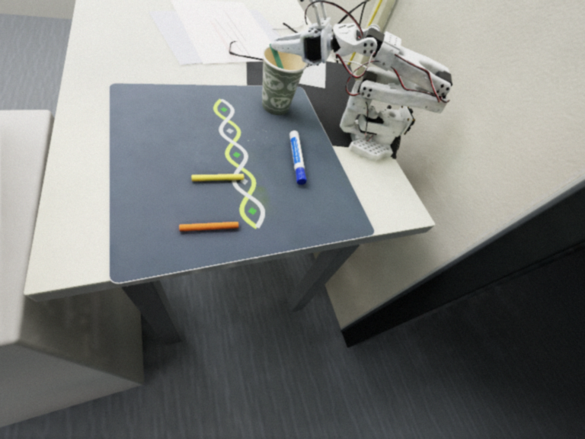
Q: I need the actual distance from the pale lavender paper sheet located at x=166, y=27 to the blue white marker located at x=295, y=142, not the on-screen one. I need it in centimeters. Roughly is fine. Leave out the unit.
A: 44
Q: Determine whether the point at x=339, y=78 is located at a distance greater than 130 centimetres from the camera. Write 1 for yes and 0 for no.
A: 0
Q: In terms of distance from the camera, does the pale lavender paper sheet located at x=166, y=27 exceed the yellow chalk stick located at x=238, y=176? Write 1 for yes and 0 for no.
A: 1
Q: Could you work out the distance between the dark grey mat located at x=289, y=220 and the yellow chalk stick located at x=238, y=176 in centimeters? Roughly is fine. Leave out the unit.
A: 11
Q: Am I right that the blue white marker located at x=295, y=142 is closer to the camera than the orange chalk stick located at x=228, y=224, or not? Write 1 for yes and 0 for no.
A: 0
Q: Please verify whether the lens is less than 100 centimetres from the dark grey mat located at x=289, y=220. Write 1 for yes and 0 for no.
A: 1
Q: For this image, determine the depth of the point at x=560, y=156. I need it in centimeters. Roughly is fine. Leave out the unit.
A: 41
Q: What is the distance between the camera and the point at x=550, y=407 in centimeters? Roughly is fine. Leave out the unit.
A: 115
